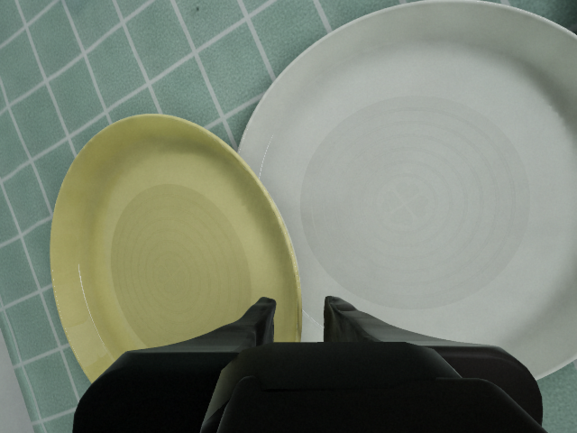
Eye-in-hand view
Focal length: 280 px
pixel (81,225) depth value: 7.6 inches
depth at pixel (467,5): 4.8 inches
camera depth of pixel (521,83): 5.2 inches
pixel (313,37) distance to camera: 6.2 inches
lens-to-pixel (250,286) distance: 5.7 inches
